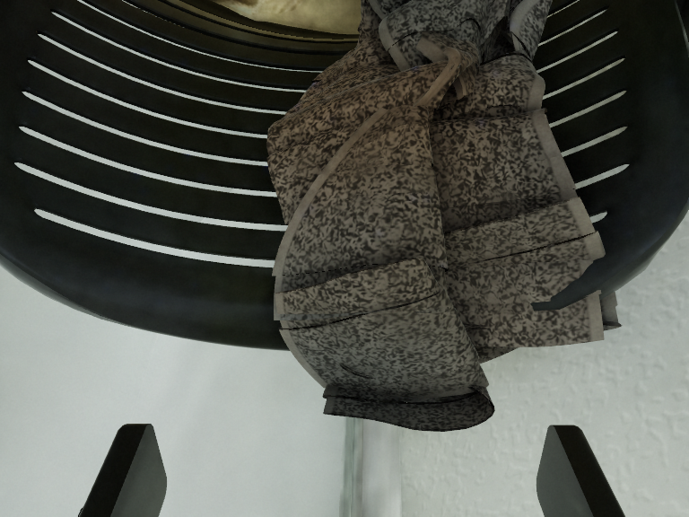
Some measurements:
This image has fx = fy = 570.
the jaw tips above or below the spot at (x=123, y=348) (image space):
Below.
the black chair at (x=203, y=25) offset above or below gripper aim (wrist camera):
Up 4.8 cm.
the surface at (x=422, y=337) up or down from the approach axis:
Down.
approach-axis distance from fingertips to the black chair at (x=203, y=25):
40.6 cm.
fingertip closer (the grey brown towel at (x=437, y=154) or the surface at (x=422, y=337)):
The surface at (x=422, y=337).
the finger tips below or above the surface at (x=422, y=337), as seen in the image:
Below.
